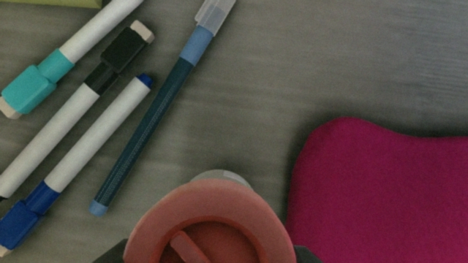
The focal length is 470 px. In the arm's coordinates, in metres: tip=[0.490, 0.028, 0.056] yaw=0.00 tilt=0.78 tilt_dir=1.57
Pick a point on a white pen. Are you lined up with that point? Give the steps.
White pen: at (39, 148)
Where the gripper would land if it went straight down: (218, 200)
Offset right in the image: about -0.086 m
Offset up in the image: about 0.025 m
Image right, in the arm's axes = (cos(yaw), sin(yaw)) = (cos(0.00), sin(0.00)) = (1.000, 0.000)
Image up, in the arm's axes = (-sin(yaw), cos(yaw)) = (0.000, 1.000)
Move = offset right * image right + offset up * image up = -0.086 * (1.000, 0.000) + 0.025 * (0.000, 1.000) = (-0.086, 0.025) m
New position = tip + move = (0.490, 0.028) + (-0.086, 0.025) = (0.404, 0.053) m
Length of the move = sqrt((-0.086)^2 + 0.025^2) = 0.090 m
Lined up (within 0.02 m)? 0.090 >= 0.02, so no
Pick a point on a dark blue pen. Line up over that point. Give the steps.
Dark blue pen: at (133, 143)
Where the gripper would land if it went straight down: (218, 200)
Offset right in the image: about -0.041 m
Offset up in the image: about 0.028 m
Image right, in the arm's axes = (cos(yaw), sin(yaw)) = (cos(0.00), sin(0.00)) = (1.000, 0.000)
Image up, in the arm's axes = (-sin(yaw), cos(yaw)) = (0.000, 1.000)
Move = offset right * image right + offset up * image up = -0.041 * (1.000, 0.000) + 0.028 * (0.000, 1.000) = (-0.041, 0.028) m
New position = tip + move = (0.490, 0.028) + (-0.041, 0.028) = (0.449, 0.056) m
Length of the move = sqrt((-0.041)^2 + 0.028^2) = 0.050 m
Lined up to begin with (within 0.02 m)? 0.050 >= 0.02, so no
